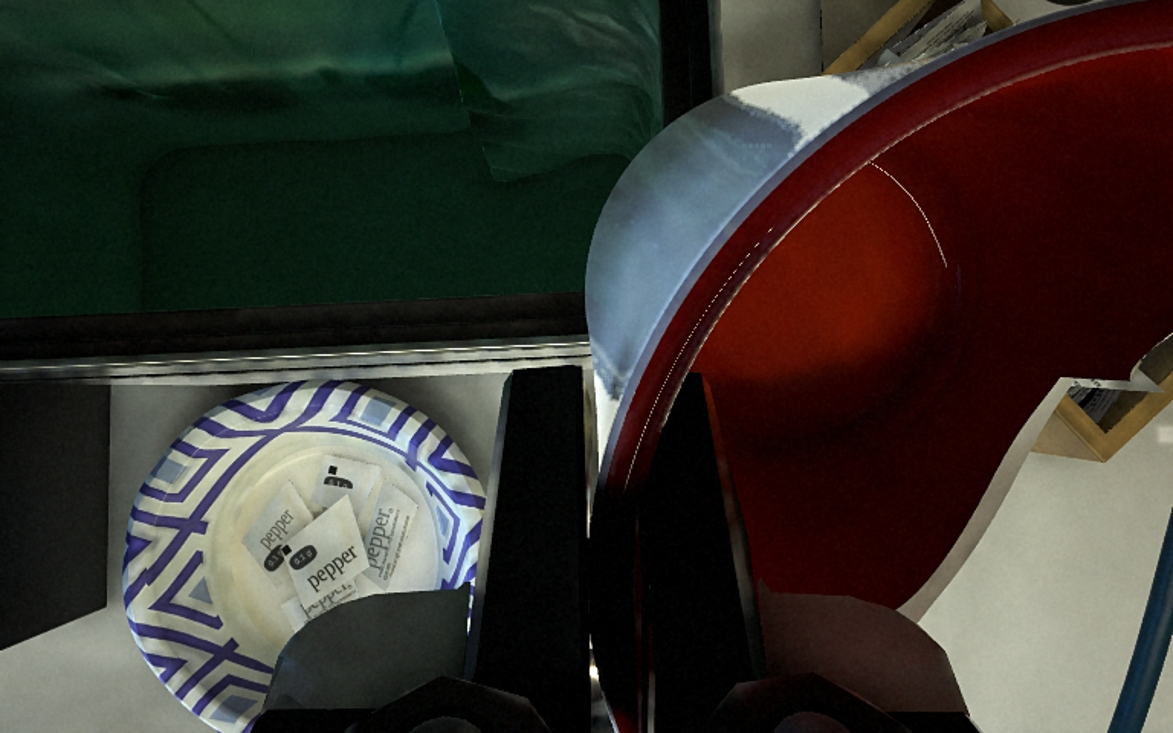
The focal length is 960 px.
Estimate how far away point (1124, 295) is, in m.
0.131
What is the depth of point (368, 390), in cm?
39.1
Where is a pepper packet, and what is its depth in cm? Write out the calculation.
Location: (315, 559)
Opposite edges: (290, 575), (358, 529)
Size in the image = √((358 − 290)² + (575 − 529)²) = 82 px
Actual size ≈ 3.6 cm
Distance = focal length × actual size / size in the image = 960 × 3.6 / 82 = 42.1 cm
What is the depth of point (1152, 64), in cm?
7.4
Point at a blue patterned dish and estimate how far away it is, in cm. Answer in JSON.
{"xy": [274, 432], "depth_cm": 40.5}
